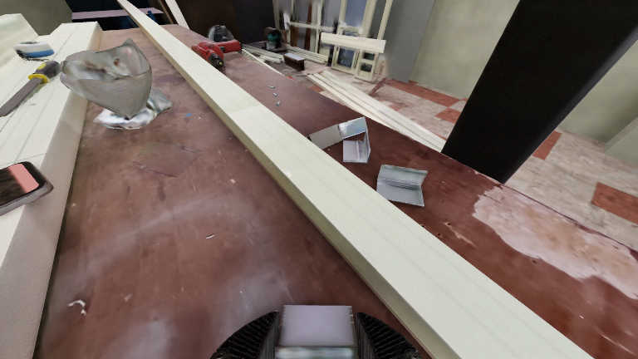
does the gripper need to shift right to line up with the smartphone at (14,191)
No
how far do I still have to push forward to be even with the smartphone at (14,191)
The smartphone at (14,191): 3.6 cm.
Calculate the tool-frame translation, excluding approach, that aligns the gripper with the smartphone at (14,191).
It's 29.7 cm to the left and 10.4 cm up in the gripper's frame.
